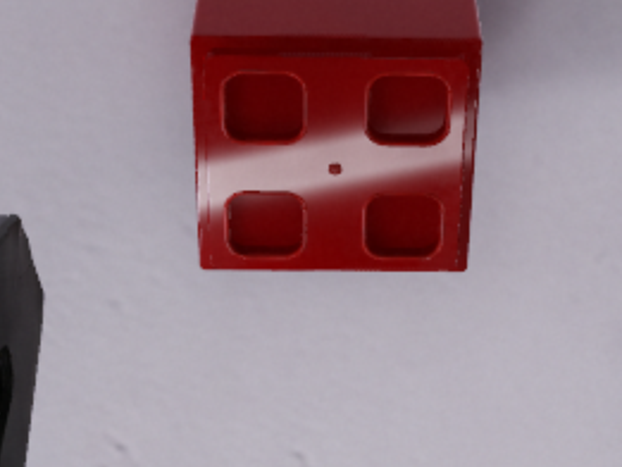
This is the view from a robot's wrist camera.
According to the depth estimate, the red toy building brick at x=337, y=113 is 17.4cm from the camera.
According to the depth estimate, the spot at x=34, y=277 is 16.2cm from the camera.
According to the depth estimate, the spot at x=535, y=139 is 22.4cm from the camera.
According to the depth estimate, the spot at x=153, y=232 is 23.4cm from the camera.
